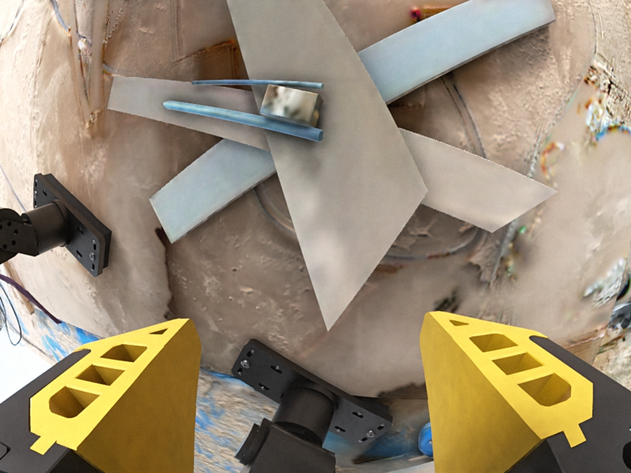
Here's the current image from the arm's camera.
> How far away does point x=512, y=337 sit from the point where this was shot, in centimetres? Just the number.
6.5
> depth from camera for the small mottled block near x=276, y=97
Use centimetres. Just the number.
17.2
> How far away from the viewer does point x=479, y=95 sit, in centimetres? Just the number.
20.2
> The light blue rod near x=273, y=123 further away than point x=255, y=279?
no
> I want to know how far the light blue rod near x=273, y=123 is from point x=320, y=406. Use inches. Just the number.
10.9
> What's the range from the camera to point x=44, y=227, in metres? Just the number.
0.297
